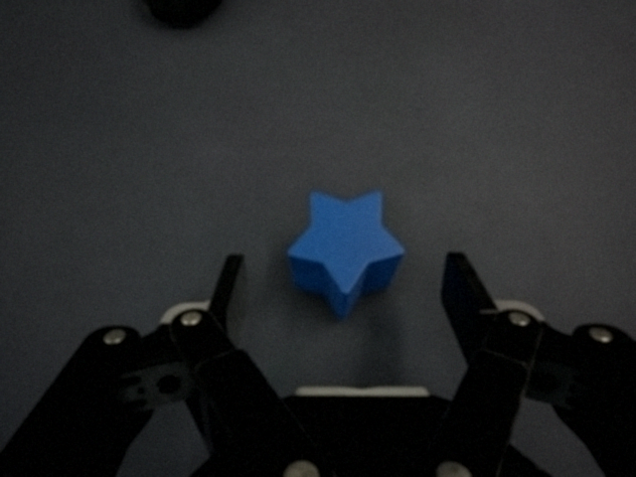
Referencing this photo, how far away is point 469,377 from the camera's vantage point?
0.311 ft

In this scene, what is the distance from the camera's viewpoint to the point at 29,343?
194mm

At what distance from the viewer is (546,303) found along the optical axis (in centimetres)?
19.8

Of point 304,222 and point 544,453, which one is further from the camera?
point 304,222

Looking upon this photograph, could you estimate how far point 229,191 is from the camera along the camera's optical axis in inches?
8.78

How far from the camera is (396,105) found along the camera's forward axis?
243 mm

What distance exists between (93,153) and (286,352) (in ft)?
0.47

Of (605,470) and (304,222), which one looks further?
(304,222)

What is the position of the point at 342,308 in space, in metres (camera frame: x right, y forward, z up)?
(0.010, 0.177, -0.028)

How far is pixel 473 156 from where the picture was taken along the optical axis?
0.754 ft

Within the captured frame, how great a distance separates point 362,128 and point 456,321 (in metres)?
0.12

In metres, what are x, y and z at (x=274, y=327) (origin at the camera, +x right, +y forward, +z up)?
(-0.019, 0.195, -0.039)

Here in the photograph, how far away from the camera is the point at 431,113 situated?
0.790ft

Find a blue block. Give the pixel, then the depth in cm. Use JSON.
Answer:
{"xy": [335, 242], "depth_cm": 16.6}

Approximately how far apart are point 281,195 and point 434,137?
8.6cm

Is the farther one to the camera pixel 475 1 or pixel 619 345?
pixel 475 1

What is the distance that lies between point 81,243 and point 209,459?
0.526 ft

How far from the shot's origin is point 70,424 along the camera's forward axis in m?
0.09
